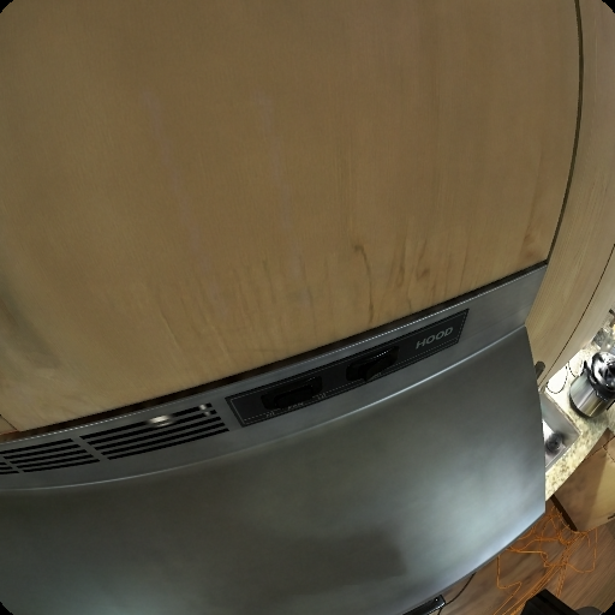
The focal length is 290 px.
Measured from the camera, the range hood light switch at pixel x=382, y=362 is 15.0 centimeters away.
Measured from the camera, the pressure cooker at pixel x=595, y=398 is 78.4 centimeters away.
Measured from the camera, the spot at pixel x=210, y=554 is 12.9 centimeters away.
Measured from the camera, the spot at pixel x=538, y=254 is 16.5 centimeters away.
